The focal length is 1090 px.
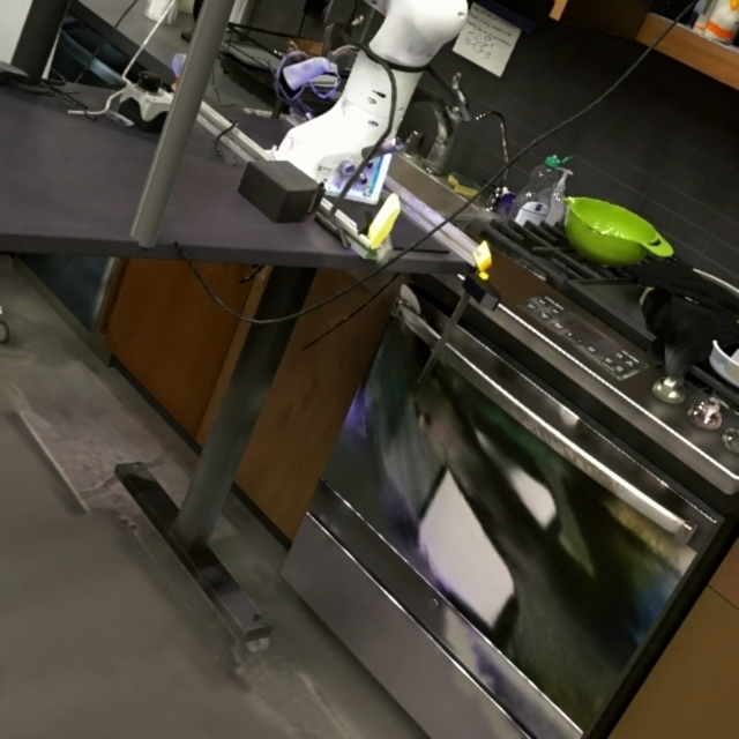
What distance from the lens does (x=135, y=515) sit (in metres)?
2.534

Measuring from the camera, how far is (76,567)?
2.304 m

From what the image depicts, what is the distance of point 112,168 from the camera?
155.9cm

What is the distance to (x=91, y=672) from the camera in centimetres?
206.6

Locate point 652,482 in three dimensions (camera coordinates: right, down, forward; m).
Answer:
(0.465, 0.185, 1.792)

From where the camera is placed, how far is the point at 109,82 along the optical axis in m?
2.751

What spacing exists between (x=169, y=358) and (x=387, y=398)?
82.2 centimetres

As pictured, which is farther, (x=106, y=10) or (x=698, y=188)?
(x=106, y=10)

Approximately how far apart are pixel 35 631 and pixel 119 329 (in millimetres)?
1030

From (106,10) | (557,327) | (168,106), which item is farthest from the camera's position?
(106,10)

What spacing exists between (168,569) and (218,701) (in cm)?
38.1

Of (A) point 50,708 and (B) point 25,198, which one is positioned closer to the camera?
(B) point 25,198

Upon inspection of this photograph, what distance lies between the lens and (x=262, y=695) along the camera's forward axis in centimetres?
218.4

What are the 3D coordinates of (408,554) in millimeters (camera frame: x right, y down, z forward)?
(77, 369, 2177)

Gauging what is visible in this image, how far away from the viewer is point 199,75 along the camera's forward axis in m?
1.283

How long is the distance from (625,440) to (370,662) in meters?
0.784

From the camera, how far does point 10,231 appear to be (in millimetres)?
1255

